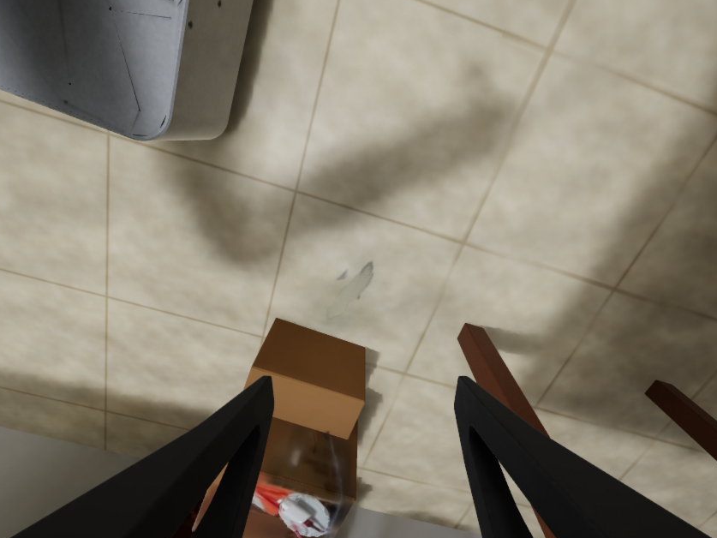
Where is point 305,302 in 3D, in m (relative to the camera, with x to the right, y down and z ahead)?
(-0.135, 0.085, 0.806)

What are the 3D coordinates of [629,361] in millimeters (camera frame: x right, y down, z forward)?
(739, 252, 855)

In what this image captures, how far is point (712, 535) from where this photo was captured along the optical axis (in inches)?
45.12

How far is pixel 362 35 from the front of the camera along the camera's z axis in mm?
573

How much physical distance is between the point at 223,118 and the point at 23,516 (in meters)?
1.145

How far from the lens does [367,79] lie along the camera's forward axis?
60.2 cm

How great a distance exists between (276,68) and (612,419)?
1.288 metres

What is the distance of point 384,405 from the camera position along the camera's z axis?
938 mm

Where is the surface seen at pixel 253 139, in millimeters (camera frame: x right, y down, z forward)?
(-222, -275, 652)

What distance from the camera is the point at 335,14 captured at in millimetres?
561

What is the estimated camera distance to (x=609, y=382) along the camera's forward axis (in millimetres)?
885

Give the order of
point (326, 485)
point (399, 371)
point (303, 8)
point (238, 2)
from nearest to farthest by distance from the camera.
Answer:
point (238, 2) → point (303, 8) → point (326, 485) → point (399, 371)

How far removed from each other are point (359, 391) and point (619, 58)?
2.778 feet

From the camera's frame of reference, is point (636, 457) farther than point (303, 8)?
Yes

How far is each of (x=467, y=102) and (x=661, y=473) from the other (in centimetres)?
131.5

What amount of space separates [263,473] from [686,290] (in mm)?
1053

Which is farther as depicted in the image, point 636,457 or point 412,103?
point 636,457

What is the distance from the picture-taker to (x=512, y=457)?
6.9cm

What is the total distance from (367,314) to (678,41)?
0.836m

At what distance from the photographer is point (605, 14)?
549mm

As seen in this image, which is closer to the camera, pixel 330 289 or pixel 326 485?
pixel 326 485

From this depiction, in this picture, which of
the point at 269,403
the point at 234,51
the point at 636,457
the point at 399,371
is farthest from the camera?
the point at 636,457

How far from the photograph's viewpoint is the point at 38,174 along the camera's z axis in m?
0.693
